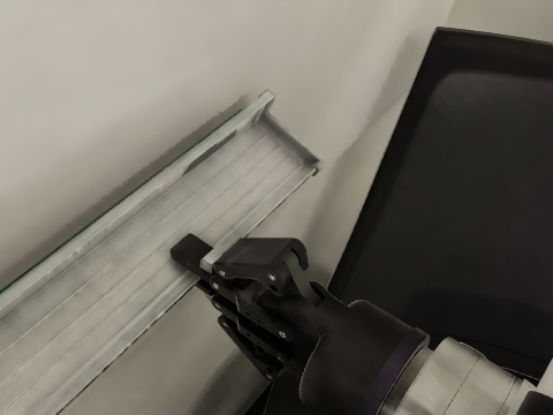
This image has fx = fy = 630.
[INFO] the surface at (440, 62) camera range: 755 mm
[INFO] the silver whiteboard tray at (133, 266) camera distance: 421 mm
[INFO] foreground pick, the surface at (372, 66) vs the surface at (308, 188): the surface at (372, 66)
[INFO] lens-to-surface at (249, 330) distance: 407 mm
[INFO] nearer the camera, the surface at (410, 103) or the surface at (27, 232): the surface at (27, 232)
